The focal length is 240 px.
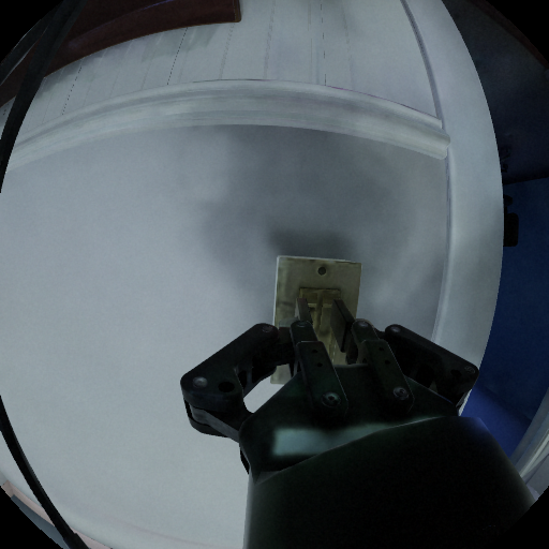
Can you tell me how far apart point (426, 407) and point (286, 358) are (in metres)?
0.07

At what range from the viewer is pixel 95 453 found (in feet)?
0.88

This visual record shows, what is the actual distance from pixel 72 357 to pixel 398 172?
48.6 centimetres

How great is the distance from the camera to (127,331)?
0.778 ft

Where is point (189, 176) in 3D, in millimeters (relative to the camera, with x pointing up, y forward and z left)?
(100, 218, 87)

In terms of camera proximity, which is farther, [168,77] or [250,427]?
[168,77]

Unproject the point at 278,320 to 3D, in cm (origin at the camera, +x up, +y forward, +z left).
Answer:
(-3.7, 19.1, -0.3)

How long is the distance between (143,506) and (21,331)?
449mm

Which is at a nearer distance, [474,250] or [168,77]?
[168,77]

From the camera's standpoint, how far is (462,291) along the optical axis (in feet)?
0.76

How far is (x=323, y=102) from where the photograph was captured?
0.19m

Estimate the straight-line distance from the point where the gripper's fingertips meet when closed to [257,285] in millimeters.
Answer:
82

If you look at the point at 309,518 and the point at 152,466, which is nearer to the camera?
the point at 309,518

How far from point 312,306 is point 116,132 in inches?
11.16

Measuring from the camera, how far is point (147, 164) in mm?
214

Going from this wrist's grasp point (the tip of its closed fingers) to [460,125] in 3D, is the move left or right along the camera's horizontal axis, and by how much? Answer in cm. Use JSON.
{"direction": "right", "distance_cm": 21.4}

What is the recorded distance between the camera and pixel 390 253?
234 millimetres

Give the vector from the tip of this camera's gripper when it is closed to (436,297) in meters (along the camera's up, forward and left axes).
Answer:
(-0.002, 0.074, -0.166)

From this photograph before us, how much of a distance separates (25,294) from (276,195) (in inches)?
16.03

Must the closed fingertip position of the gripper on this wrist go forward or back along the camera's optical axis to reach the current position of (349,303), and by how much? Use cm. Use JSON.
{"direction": "forward", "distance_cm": 2.3}

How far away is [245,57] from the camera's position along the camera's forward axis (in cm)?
19.7

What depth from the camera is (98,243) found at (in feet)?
0.73

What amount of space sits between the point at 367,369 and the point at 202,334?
0.19 m

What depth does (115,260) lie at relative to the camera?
0.743ft

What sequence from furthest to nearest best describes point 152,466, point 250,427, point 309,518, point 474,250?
point 152,466 > point 474,250 > point 250,427 > point 309,518

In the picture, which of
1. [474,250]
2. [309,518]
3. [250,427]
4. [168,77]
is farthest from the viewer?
[474,250]

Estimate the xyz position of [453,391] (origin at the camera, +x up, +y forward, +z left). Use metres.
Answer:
(-0.050, 0.074, -0.077)
